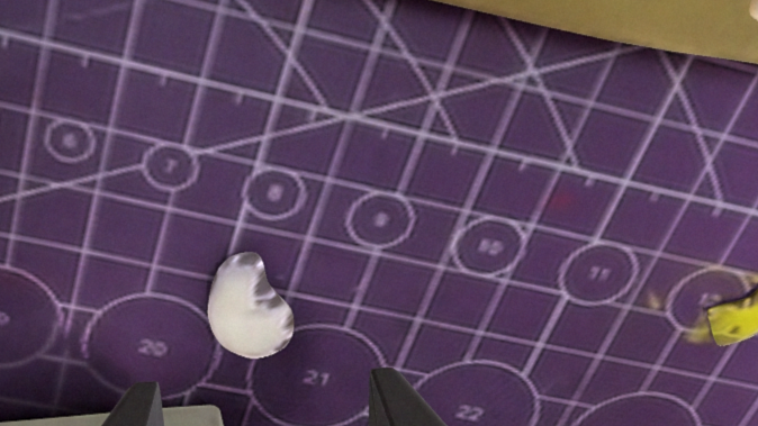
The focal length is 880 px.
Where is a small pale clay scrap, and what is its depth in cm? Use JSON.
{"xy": [236, 289], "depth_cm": 12.5}
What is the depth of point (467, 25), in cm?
11.2
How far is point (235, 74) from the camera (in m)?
0.114
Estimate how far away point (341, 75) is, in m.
0.115
